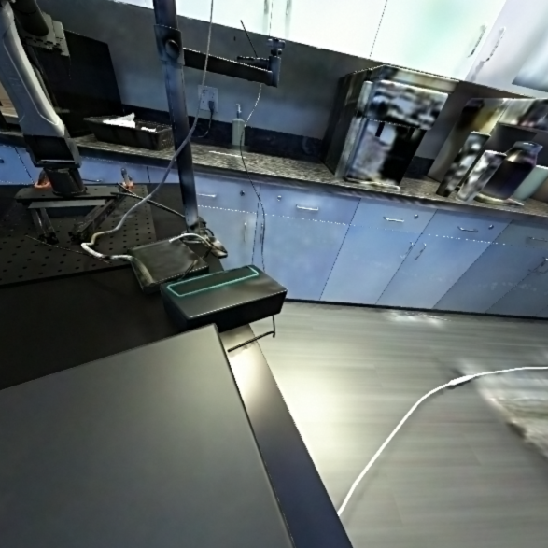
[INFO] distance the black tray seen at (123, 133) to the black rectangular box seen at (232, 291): 100.1 centimetres.
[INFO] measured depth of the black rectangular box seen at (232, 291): 34.4 centimetres.
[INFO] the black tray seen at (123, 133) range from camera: 88.4 centimetres.
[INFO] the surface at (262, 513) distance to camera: 15.6 centimetres.
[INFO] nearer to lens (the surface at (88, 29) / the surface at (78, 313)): The surface at (78, 313).
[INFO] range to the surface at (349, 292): 144.6 centimetres.
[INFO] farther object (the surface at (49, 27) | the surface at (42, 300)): The surface at (49, 27).
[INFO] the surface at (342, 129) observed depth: 101.1 centimetres.
